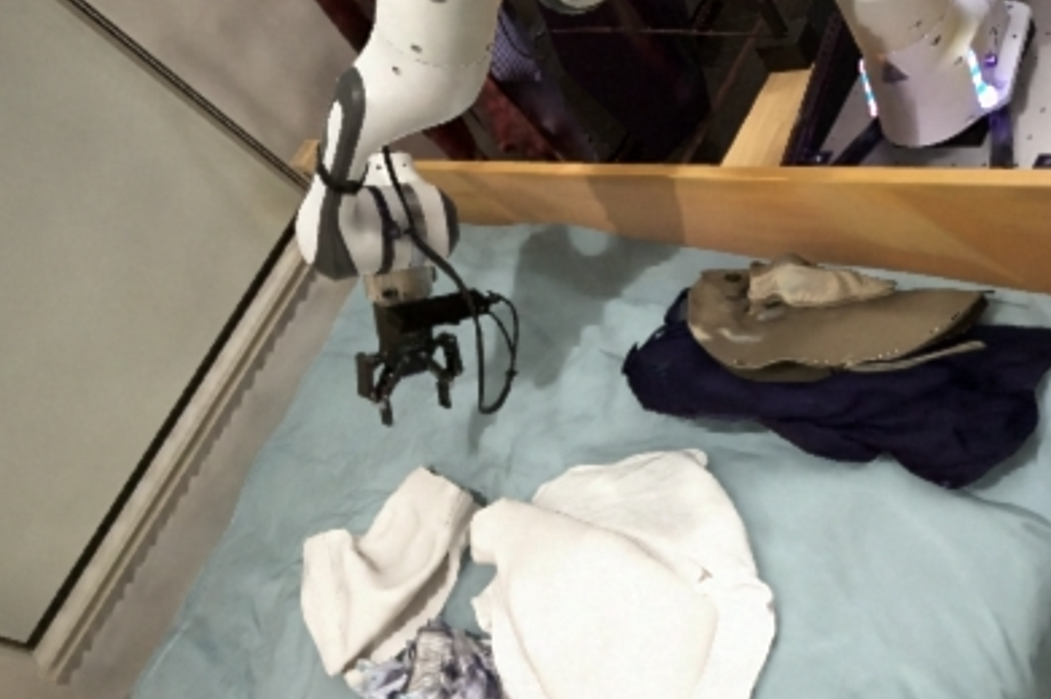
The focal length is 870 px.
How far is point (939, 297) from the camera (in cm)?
91.6
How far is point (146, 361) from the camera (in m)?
2.003
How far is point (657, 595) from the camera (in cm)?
94.0
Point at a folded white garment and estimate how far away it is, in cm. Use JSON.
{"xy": [415, 579], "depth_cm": 120.1}
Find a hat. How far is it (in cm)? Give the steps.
Location: (818, 315)
Edges: (688, 317), (978, 317)
Size in the image = 978 − 688 = 290 px
Actual size ≈ 33.2 cm
Depth = focal length × actual size ÷ size in the image = 870 × 33.2 ÷ 290 = 99.6 cm
